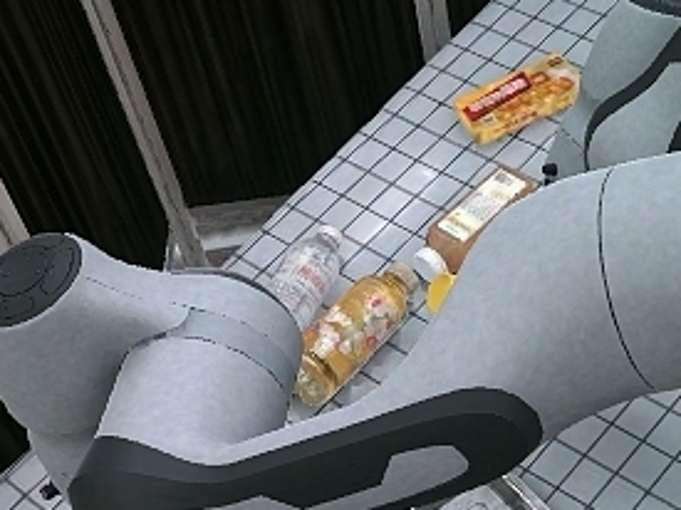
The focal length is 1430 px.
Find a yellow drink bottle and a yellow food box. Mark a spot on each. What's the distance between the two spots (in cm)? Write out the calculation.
Yellow drink bottle: pixel (325, 362), depth ≈ 149.1 cm
Yellow food box: pixel (518, 102), depth ≈ 173.2 cm
Gap across the image ≈ 39.4 cm
Depth gap = 173.2 − 149.1 = 24.1 cm
Total distance = √(gap across the image² + depth gap²) = √(39.4² + 24.1²) = 46.2 cm
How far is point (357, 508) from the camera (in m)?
0.701
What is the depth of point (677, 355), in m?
0.636
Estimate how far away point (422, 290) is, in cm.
161.0
